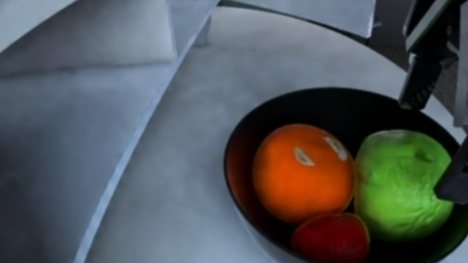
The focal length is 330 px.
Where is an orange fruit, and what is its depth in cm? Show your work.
Location: (294, 174)
Edges: (254, 187), (351, 157)
Size in pixels = √((351 - 254)² + (187 - 157)²) = 102 px
Physical size ≈ 6.8 cm
Distance = focal length · physical size / size in pixels = 330 · 6.8 / 102 = 22.0 cm
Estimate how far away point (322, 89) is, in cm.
26.2
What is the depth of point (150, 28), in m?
0.261
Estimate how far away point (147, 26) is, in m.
0.260
